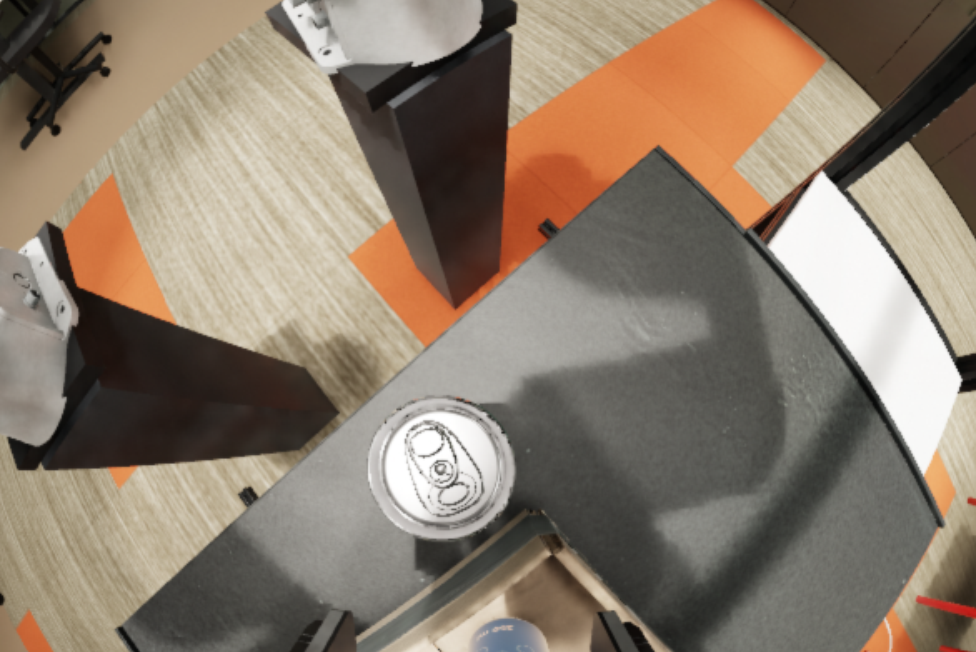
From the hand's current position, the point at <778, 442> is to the right.
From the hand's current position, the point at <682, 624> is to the right.
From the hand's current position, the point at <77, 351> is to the left.
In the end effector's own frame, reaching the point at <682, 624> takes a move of 5.8 inches to the right, 3.7 inches down and 4.6 inches forward.
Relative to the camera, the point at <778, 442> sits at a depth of 10.4 inches.
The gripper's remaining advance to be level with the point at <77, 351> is 5.1 inches.
